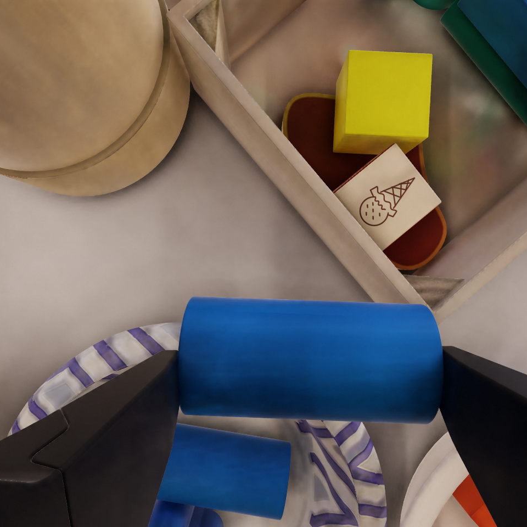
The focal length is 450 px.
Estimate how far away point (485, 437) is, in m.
0.084
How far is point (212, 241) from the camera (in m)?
0.203
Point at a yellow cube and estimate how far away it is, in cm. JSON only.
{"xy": [394, 87], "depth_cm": 15.6}
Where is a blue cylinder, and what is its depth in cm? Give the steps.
Location: (235, 375)
Endpoints: (177, 355), (443, 365)
Size in the image = sqrt((443 - 177)^2 + (365 - 355)^2) = 266 px
True size ≈ 5.9 cm
Distance = focal length * true size / size in the image = 450 * 5.9 / 266 = 10.0 cm
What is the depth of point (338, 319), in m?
0.104
